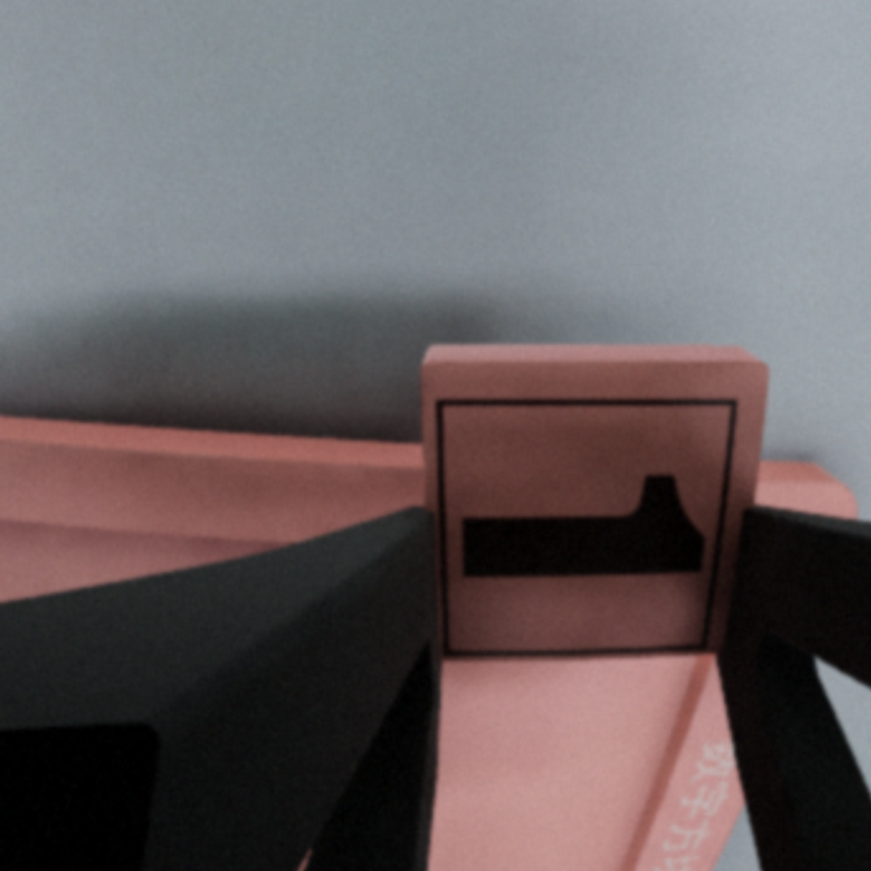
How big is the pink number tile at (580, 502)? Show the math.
Physical size ≈ 3.0 cm
Edges: (425, 502), (753, 502)
Apparent size = 753 − 425 = 328 px
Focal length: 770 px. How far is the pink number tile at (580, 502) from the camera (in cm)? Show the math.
Distance from the camera = focal length × physical size ÷ apparent size = 770 × 3.0 ÷ 328 = 7.0 cm
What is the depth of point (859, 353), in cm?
13.9
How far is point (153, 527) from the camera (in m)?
0.11
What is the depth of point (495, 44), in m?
0.11
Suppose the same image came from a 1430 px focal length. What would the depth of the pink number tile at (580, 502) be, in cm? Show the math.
Distance from the camera = focal length × physical size ÷ apparent size = 1430 × 3.0 ÷ 328 = 13.1 cm
